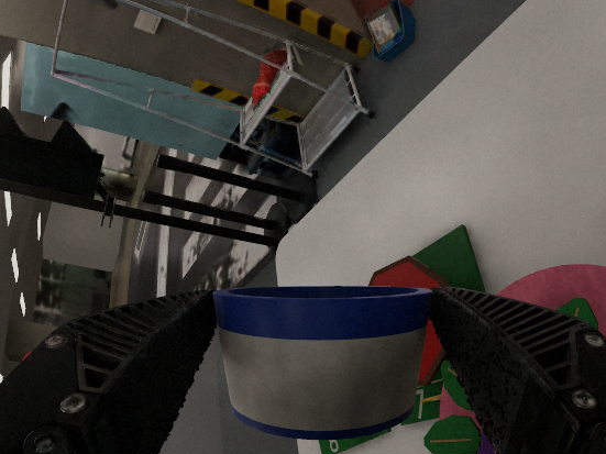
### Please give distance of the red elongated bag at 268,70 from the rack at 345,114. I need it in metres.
0.45 m

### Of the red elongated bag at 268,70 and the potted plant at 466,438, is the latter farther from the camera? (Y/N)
N

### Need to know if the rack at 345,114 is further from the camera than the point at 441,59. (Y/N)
Y

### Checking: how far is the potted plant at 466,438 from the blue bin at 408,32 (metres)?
1.94 m

